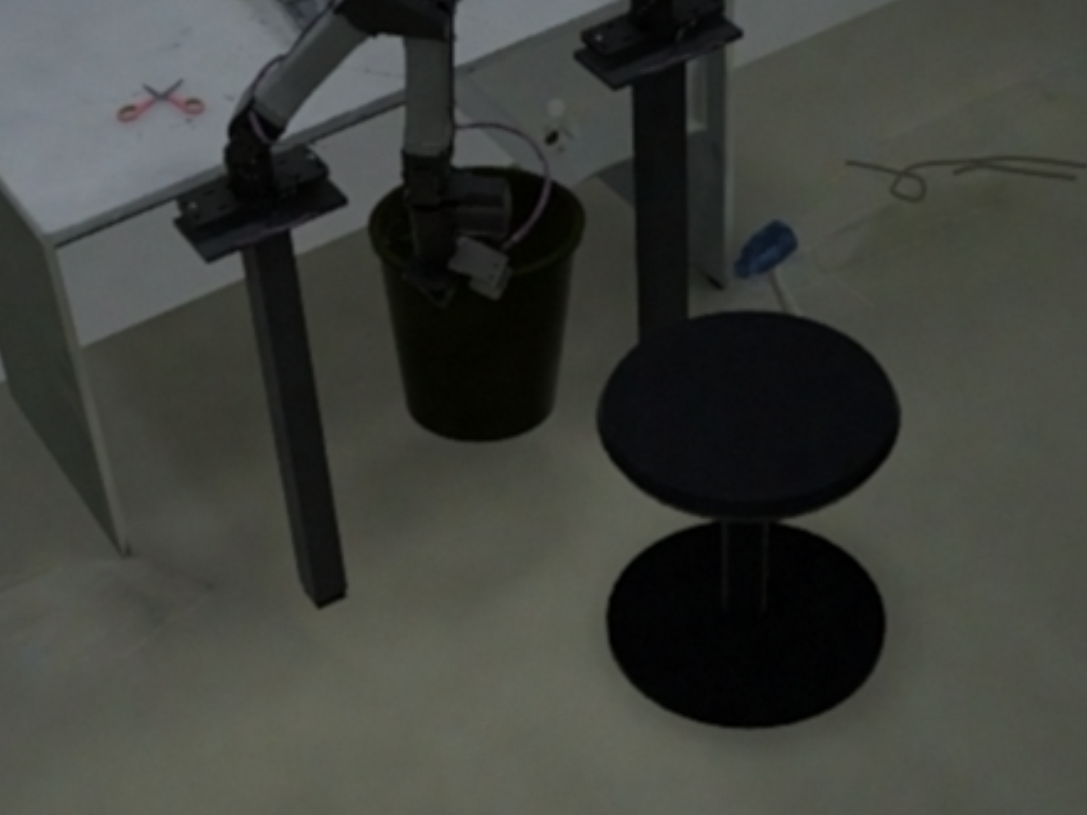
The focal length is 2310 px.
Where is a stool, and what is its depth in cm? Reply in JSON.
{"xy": [692, 606], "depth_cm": 337.4}
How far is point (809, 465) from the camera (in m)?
2.974
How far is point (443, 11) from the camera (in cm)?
273.6
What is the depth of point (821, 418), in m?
3.031
